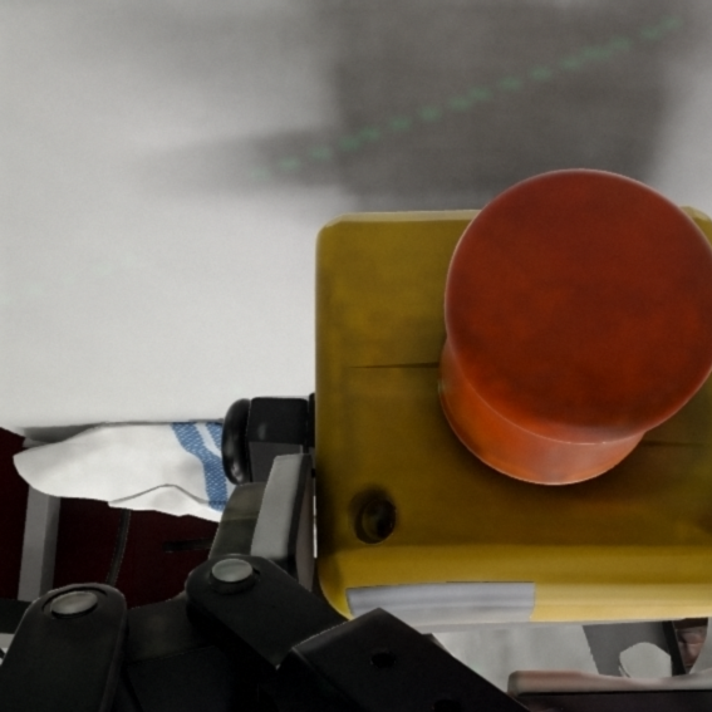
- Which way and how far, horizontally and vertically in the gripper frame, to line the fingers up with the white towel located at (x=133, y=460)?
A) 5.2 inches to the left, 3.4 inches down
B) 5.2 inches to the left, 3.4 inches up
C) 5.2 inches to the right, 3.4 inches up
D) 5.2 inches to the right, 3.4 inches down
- A) 5.2 inches to the left, 3.4 inches down
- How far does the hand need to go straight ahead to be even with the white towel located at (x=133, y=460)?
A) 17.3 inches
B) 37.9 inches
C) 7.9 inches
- C) 7.9 inches
